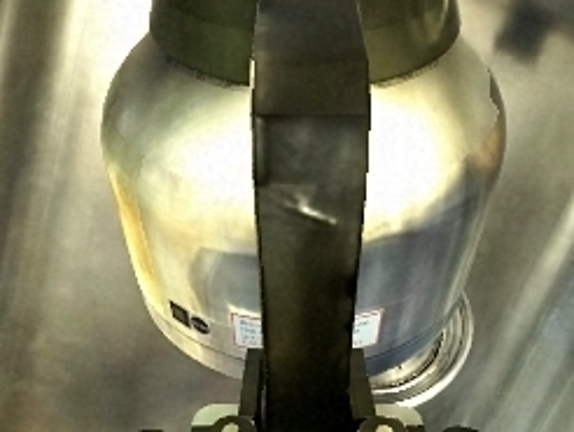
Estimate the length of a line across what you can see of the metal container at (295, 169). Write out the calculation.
Real size ≈ 13.7 cm
Edge pixels: (110, 183), (497, 183)
Size in pixels = 497 − 110 = 387 px
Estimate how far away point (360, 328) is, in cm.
21.9
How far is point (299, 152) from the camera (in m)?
0.12
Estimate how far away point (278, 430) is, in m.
0.18
